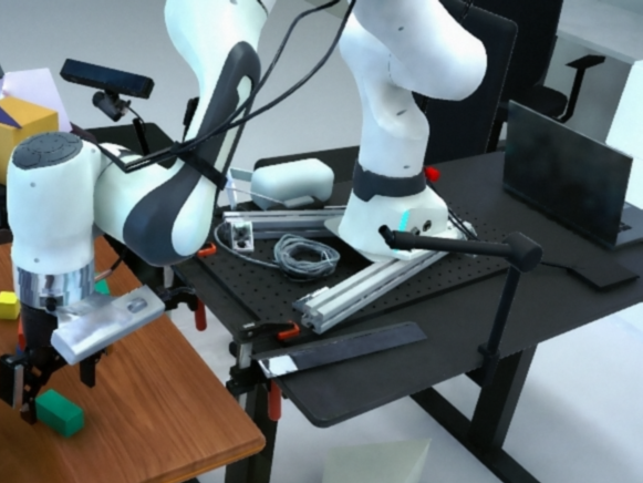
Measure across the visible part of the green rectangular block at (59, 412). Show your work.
Real size ~ 3.8 cm
Edges: (50, 426), (68, 400)
Size in pixels = sqrt((68 - 50)**2 + (426 - 400)**2) = 32 px
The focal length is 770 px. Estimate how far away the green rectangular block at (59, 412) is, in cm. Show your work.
Depth = focal length * real size / size in pixels = 770 * 3.8 / 32 = 91.4 cm
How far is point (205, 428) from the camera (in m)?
1.002
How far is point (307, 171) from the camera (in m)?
1.549
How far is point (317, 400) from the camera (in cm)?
108.9
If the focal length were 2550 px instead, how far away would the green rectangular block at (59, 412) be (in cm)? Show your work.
Depth = focal length * real size / size in pixels = 2550 * 3.8 / 32 = 302.8 cm
